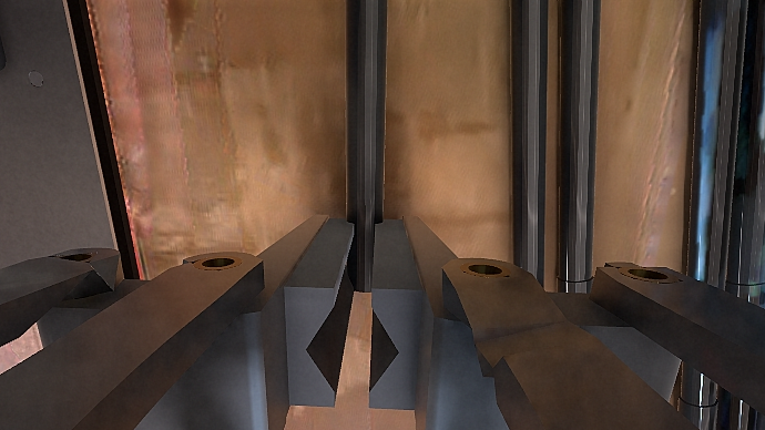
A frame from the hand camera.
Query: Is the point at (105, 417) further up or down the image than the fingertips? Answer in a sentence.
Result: In the image, the point at (105, 417) appears further down.
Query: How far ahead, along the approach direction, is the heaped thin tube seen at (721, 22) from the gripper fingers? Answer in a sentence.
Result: Moving straight along its axis, the tool tip reaches the level of the heaped thin tube seen at (721, 22) after 8 millimeters.
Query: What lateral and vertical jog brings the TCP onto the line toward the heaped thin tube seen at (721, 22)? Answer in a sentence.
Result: The horizontal and vertical correction to target the heaped thin tube seen at (721, 22) is 87 millimeters right and 59 millimeters up.
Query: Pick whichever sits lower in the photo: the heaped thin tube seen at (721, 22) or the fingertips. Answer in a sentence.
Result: In the photo, the fingertips appear lower than the heaped thin tube seen at (721, 22).
